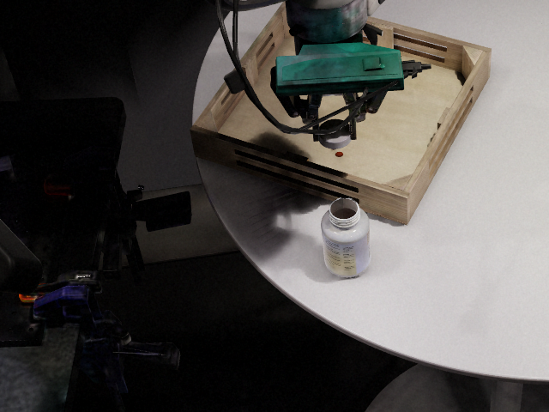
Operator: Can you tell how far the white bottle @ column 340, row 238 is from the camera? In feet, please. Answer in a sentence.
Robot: The depth of the white bottle @ column 340, row 238 is 4.8 feet.
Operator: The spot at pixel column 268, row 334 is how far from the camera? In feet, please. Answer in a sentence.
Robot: The scene depth at the spot at pixel column 268, row 334 is 9.1 feet.
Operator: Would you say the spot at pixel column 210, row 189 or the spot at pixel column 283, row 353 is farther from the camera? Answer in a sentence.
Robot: Checking the spot at pixel column 210, row 189 against the spot at pixel column 283, row 353, the farther from the camera turns out to be the spot at pixel column 283, row 353.
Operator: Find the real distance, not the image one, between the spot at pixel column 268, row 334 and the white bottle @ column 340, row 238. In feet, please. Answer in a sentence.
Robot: The Euclidean distance from the spot at pixel column 268, row 334 to the white bottle @ column 340, row 238 measures 4.4 feet.
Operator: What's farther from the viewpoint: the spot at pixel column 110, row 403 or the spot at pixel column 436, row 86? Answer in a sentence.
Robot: Comparing how far the spot at pixel column 110, row 403 and the spot at pixel column 436, row 86 are from the camera, the farther is the spot at pixel column 110, row 403.
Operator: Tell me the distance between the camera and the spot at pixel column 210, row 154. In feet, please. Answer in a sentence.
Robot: In this image, the depth of the spot at pixel column 210, row 154 is roughly 5.4 feet.
